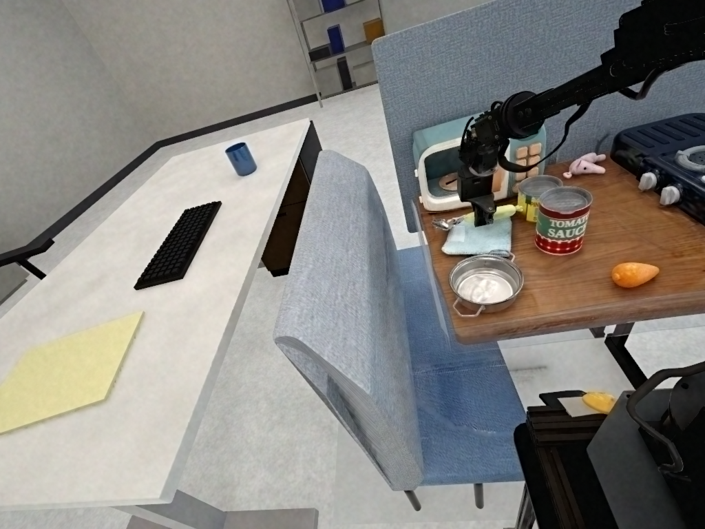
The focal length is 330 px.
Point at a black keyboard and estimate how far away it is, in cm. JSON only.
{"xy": [181, 242], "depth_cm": 88.9}
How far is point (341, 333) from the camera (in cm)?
40.8
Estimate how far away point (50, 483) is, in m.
0.473
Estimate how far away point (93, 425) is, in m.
0.530
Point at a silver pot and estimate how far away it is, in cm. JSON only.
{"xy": [485, 292], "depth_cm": 49.3}
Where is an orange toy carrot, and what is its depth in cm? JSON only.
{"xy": [628, 271], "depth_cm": 42.0}
